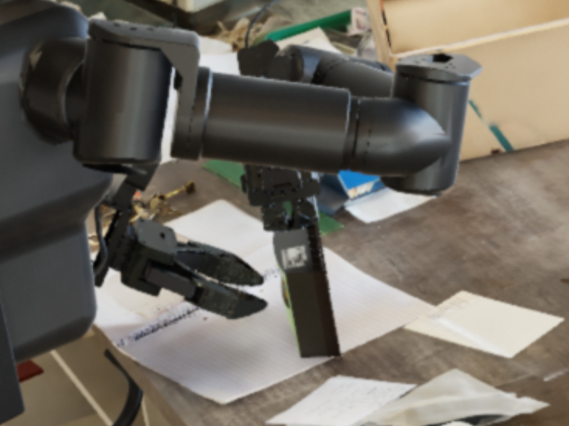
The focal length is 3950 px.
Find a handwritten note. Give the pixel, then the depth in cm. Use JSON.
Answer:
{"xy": [312, 412], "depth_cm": 425.3}

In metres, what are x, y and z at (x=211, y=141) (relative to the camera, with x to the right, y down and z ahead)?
(-0.071, -0.069, 3.821)

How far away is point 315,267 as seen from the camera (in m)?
4.370

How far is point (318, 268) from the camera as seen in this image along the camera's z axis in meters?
4.372

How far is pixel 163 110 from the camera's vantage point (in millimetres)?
3835

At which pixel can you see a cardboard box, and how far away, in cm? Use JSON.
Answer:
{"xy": [538, 19], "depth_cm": 500.9}

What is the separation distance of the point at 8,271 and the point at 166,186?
956mm

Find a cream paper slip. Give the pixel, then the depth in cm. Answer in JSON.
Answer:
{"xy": [462, 312], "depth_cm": 444.7}

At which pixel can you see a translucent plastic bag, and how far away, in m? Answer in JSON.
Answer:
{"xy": [476, 403], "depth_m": 4.192}

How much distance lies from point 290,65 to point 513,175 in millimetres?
741

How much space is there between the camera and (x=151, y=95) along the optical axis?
12.511 ft

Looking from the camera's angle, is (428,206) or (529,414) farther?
(428,206)

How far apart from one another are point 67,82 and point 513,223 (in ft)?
3.088

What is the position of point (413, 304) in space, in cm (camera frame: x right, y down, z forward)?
(14.6, 10.4, 448.5)

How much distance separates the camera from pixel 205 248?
4476 mm

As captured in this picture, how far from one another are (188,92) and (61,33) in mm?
177

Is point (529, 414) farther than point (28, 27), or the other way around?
point (529, 414)

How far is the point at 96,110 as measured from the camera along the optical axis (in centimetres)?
381.3

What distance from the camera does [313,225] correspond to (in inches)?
176.12

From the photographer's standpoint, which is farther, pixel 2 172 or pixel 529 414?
pixel 529 414

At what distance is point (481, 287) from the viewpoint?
4.501m
